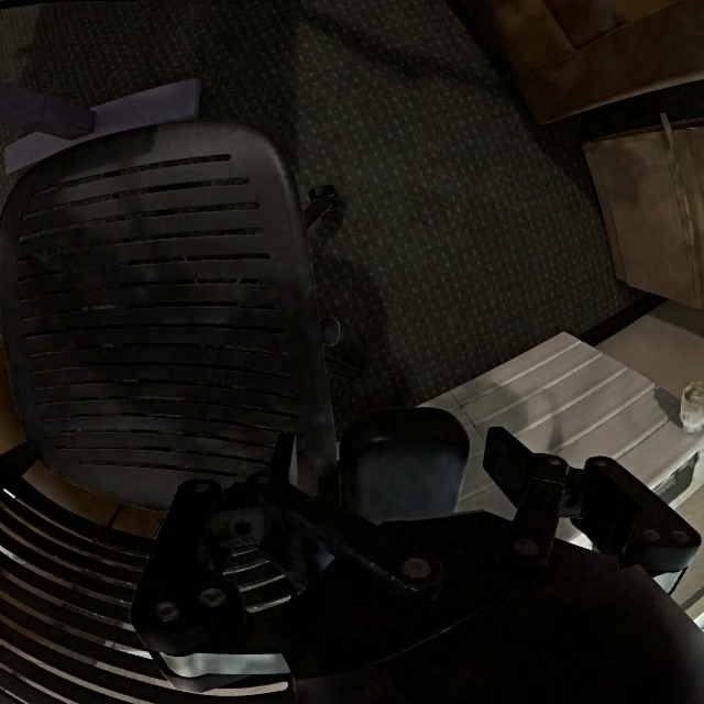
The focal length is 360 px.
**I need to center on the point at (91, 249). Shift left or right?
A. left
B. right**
A. left

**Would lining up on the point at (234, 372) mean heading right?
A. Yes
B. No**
B. No

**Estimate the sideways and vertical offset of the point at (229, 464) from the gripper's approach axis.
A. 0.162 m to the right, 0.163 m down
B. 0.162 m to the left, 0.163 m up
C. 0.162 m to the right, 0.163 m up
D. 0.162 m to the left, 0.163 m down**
D. 0.162 m to the left, 0.163 m down

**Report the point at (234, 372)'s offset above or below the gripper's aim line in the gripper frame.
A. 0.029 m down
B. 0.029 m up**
A. 0.029 m down

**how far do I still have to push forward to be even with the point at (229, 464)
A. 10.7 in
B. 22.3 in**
A. 10.7 in

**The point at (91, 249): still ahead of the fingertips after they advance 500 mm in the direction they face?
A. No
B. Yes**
A. No

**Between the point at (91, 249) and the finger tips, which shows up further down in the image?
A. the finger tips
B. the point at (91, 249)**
A. the finger tips

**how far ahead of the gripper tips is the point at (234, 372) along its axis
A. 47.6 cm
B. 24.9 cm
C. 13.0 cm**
B. 24.9 cm

